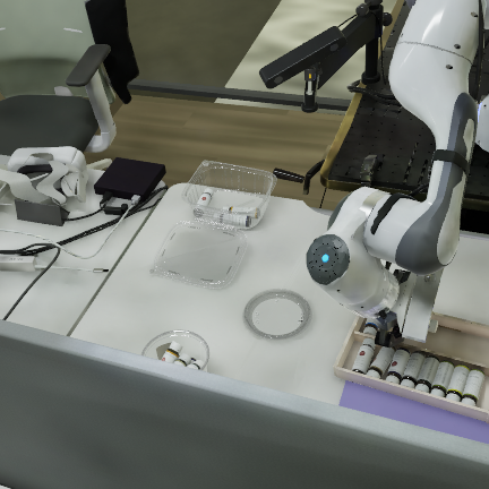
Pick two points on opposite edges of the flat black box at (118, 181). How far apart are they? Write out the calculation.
True size ≈ 14.6 cm
Edge pixels: (96, 181), (159, 181)
Apparent size = 159 - 96 = 63 px
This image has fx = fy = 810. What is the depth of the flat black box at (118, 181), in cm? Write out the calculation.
Depth = focal length * true size / apparent size = 810 * 14.6 / 63 = 187.7 cm
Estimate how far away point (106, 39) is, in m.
2.590
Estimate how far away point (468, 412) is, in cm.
127.5
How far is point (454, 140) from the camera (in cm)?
112.2
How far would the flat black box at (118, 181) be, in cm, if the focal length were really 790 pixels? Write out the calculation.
Depth = focal length * true size / apparent size = 790 * 14.6 / 63 = 183.1 cm
